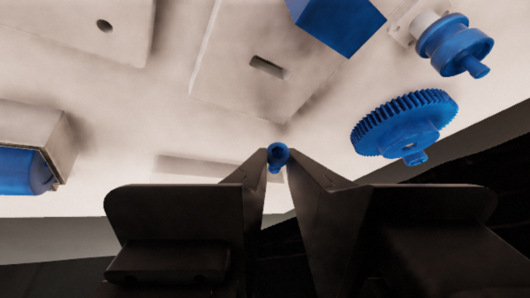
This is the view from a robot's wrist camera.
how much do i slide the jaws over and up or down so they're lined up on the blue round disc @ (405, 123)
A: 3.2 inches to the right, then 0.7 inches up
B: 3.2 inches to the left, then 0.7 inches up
A: 3.2 inches to the right, then 0.7 inches up
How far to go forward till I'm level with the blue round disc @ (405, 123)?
0.4 inches
